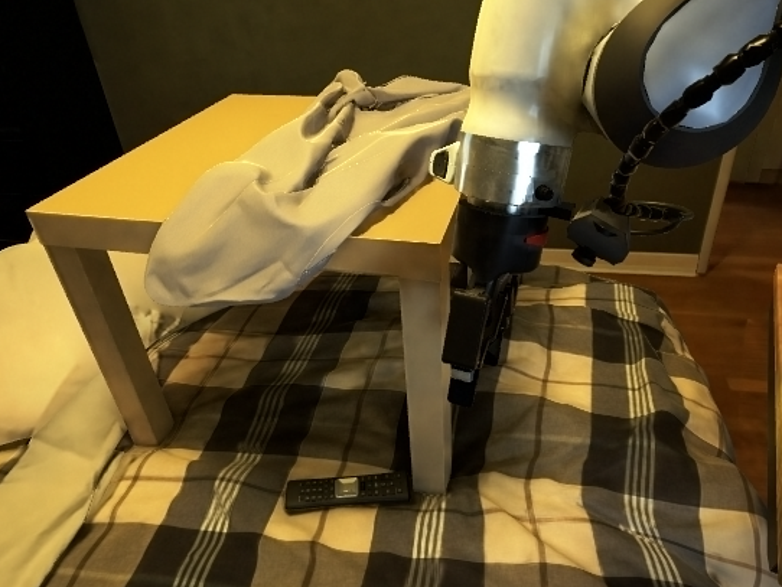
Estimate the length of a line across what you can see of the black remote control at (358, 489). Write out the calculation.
Real size ~ 18.3 cm
Opposite edges: (285, 494), (409, 486)
Size in pixels = sqrt((409 - 285)**2 + (494 - 486)**2) = 124 px
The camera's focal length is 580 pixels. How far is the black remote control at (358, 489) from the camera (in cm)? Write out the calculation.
Distance from the camera = focal length * real size / size in pixels = 580 * 18.3 / 124 = 85.6 cm
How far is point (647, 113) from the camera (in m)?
0.322
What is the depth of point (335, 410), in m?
0.999
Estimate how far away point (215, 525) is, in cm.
83.0
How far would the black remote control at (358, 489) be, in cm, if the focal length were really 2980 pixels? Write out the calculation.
Distance from the camera = focal length * real size / size in pixels = 2980 * 18.3 / 124 = 439.8 cm
